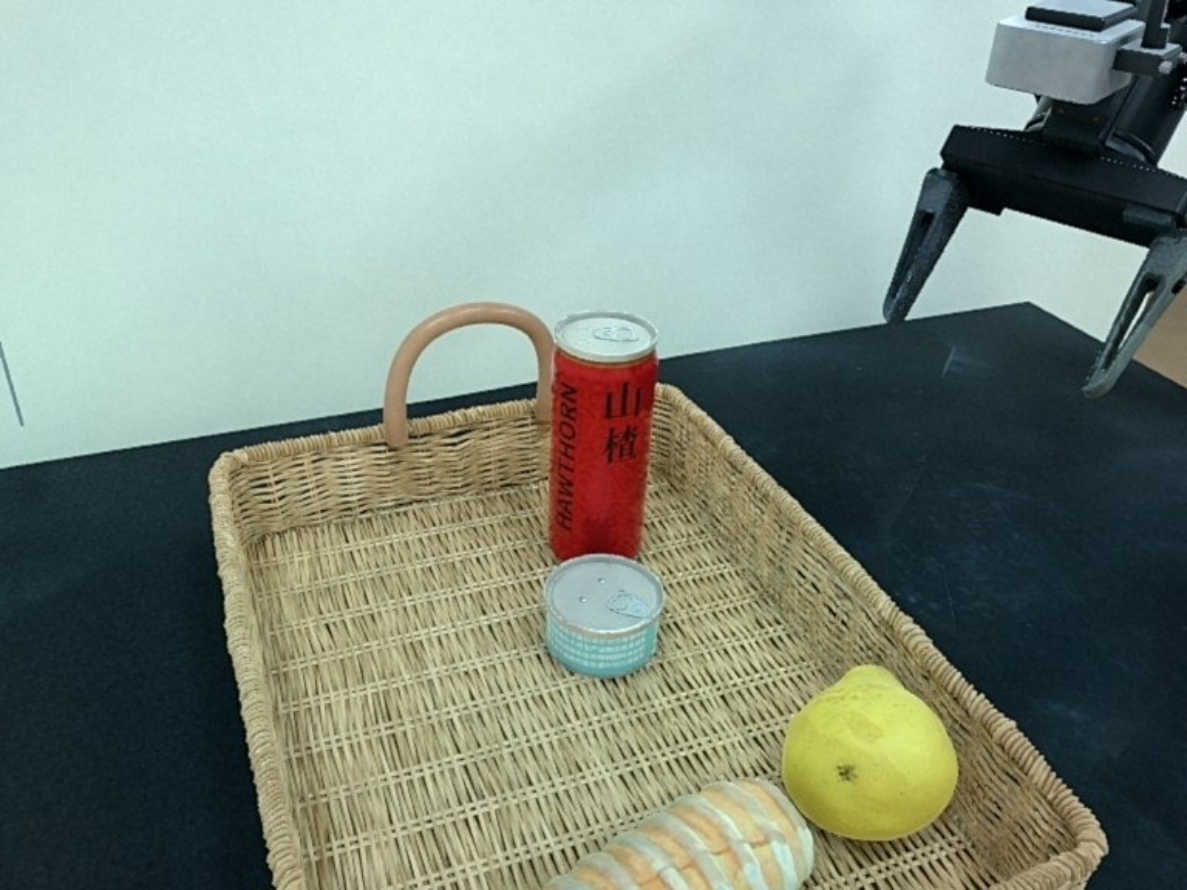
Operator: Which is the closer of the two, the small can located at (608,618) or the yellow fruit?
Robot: Going with the yellow fruit.
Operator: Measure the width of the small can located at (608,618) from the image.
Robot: Probably around 0.06 m.
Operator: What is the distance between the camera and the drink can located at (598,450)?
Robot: That's 0.54 m.
